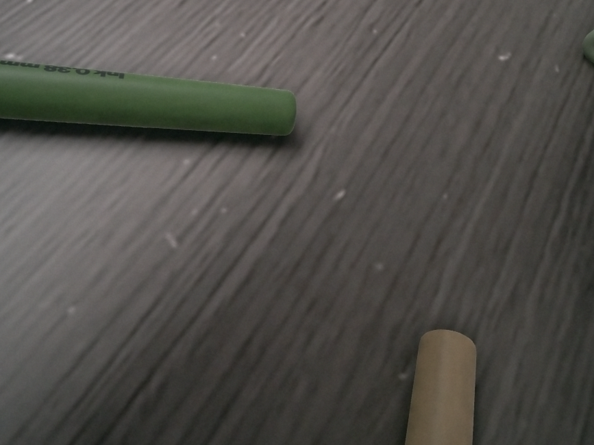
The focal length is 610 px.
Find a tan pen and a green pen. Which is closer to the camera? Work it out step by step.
Tan pen: at (449, 415), depth ≈ 9.7 cm
Green pen: at (56, 103), depth ≈ 11.7 cm
Compare the depths: 9.7 < 11.7
Closer: tan pen
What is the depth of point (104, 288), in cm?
10.8
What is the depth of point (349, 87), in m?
0.147
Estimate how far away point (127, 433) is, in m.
0.096
